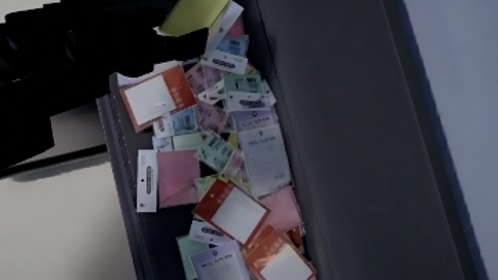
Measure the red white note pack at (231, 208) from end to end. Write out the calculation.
Physical size ≈ 12.7 cm
Edges: (206, 191), (259, 229)
Size in the image = sqrt((259 - 206)^2 + (229 - 191)^2) = 65 px
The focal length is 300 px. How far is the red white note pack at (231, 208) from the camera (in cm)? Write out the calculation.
Depth = focal length * physical size / size in the image = 300 * 12.7 / 65 = 58.6 cm
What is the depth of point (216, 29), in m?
0.497
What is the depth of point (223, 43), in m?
0.623
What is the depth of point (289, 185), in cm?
62.0
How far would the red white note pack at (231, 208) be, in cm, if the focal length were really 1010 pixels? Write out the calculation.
Depth = focal length * physical size / size in the image = 1010 * 12.7 / 65 = 197.3 cm
